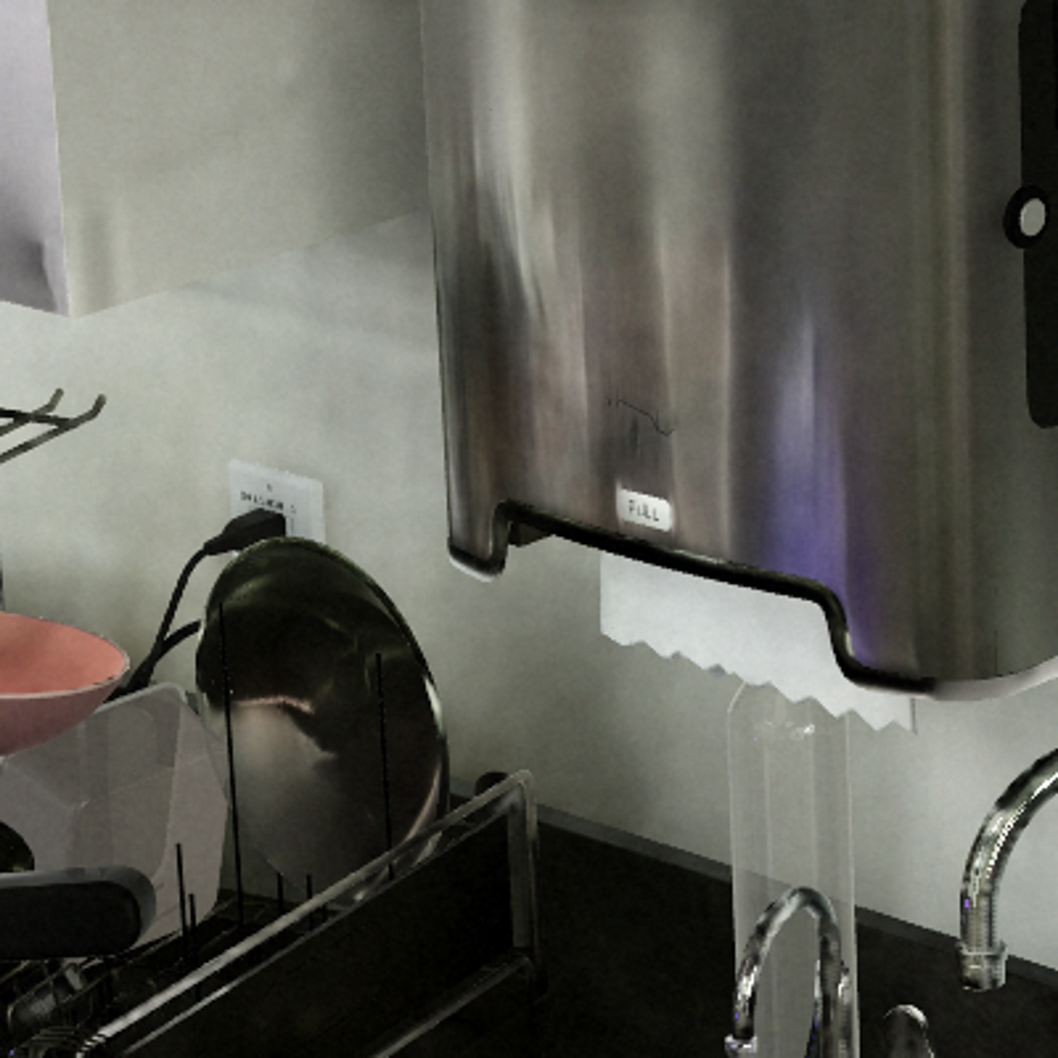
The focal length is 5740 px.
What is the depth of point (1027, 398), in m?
2.483
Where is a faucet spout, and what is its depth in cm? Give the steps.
Pixel: (995, 845)
Opposite edges: (966, 989), (1028, 767)
Size in pixels = √((1028 − 966)² + (989 − 767)²) = 230 px
Real size ≈ 10.2 cm
Distance from the camera = focal length × real size / size in pixels = 5740 × 10.2 / 230 = 254.6 cm
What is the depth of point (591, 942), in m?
2.994
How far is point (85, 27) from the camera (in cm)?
264.7
